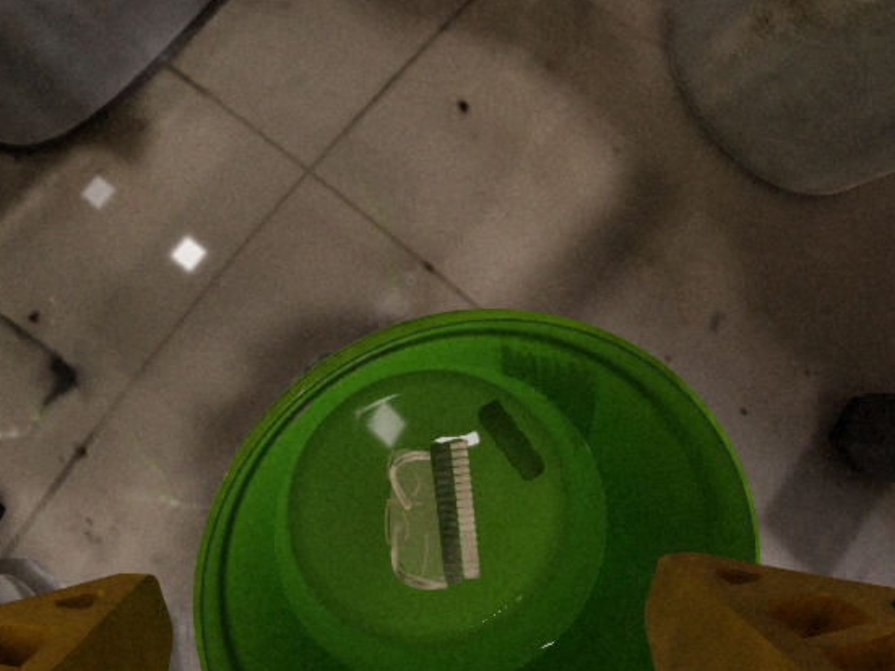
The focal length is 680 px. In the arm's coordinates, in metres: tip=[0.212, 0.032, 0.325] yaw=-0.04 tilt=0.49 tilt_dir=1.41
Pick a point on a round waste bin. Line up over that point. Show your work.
Round waste bin: at (809, 75)
Spot straight below the gripper: (368, 452)
Offset right in the picture ≈ 0.241 m
Offset up in the picture ≈ 0.185 m
Picture right, in the arm's axes = (cos(yaw), sin(yaw)) = (cos(-0.04), sin(-0.04)) = (0.999, -0.040)
Picture up, in the arm's axes = (-sin(yaw), cos(yaw)) = (0.040, 0.999)
Move = offset right × picture right + offset up × picture up = 0.241 × (0.999, -0.040) + 0.185 × (0.040, 0.999) = (0.248, 0.175) m
New position = tip + move = (0.212, 0.032) + (0.248, 0.175) = (0.460, 0.207) m
Length of the move = √(0.248² + 0.175²) = 0.304 m
Lined up to begin with (within 0.02 m)? 0.304 ≥ 0.02, so no
